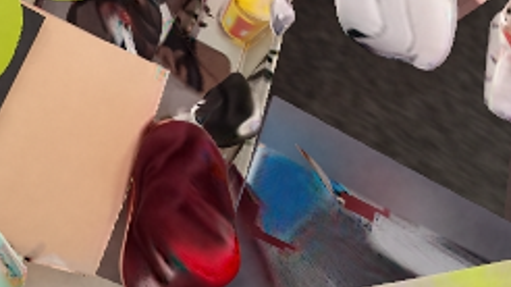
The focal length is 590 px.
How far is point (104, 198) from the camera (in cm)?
113.1
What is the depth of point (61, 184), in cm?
110.3
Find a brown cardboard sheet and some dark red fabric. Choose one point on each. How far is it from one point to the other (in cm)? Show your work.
Brown cardboard sheet: pixel (69, 173), depth ≈ 111.4 cm
Dark red fabric: pixel (169, 246), depth ≈ 108.6 cm
Difference in the image plane ≈ 23.6 cm
Depth difference = 111.4 − 108.6 = 2.8 cm
Straight-line distance = √(difference in the image plane² + depth difference²) = √(23.6² + 2.8²) = 23.8 cm
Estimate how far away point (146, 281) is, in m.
1.128
